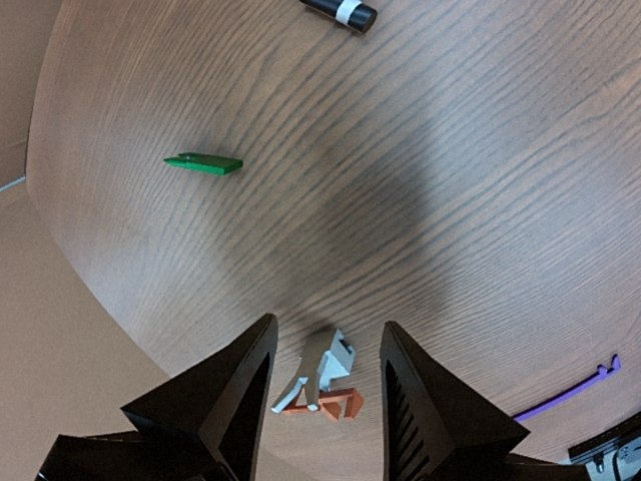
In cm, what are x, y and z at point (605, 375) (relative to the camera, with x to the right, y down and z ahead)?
(23.8, 11.2, 14.3)

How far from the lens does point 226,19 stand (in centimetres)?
12.6

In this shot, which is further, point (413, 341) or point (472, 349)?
point (472, 349)

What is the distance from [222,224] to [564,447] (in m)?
0.441

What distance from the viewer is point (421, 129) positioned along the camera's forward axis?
5.05 inches

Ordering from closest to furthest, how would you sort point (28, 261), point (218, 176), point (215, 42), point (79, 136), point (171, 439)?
point (171, 439), point (215, 42), point (218, 176), point (79, 136), point (28, 261)

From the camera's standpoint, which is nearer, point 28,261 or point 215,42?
point 215,42

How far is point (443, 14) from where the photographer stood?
9.9 cm

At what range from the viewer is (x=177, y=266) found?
8.77 inches

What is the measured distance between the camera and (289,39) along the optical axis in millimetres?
125

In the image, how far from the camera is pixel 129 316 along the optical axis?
299 mm

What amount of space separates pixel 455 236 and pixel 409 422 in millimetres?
108

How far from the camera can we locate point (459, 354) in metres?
0.180

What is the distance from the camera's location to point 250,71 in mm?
138

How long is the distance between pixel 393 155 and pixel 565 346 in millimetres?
185

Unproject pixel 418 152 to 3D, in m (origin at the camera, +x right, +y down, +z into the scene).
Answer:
(0.048, -0.043, 0.134)

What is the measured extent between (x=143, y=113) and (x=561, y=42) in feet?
0.837
